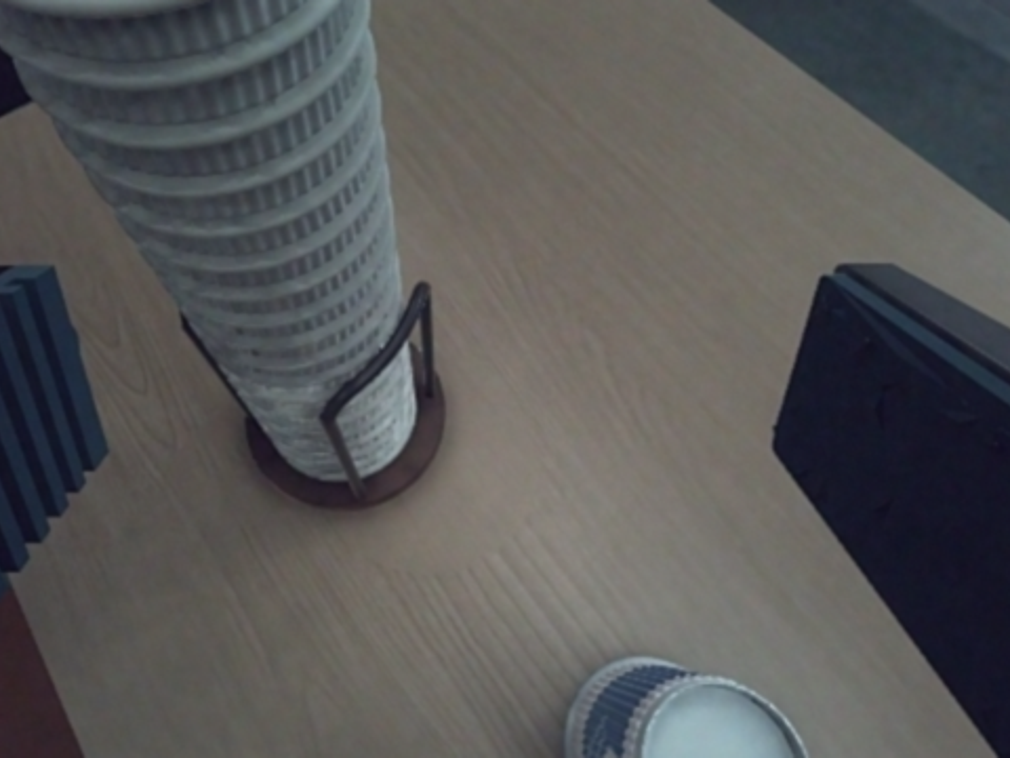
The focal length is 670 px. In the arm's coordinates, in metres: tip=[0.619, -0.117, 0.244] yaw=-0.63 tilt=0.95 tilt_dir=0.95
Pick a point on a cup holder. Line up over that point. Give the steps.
Cup holder: at (310, 495)
Spot straight below the gripper: (444, 617)
Gap right in the image ≈ -0.068 m
Gap up in the image ≈ 0.058 m
Image right, in the arm's axes = (cos(yaw), sin(yaw)) = (cos(-0.63), sin(-0.63)) = (0.808, -0.589)
Image up, in the arm's axes = (-sin(yaw), cos(yaw)) = (0.589, 0.808)
Move = gap right × image right + gap up × image up = -0.068 × (0.808, -0.589) + 0.058 × (0.589, 0.808) = (-0.021, 0.087) m
Goal = tip + move = (0.619, -0.117) + (-0.021, 0.087) = (0.598, -0.030) m
Distance to move = √((-0.021)² + 0.087²) = 0.089 m
Lined up before the move (within 0.02 m)? 0.089 ≥ 0.02, so no
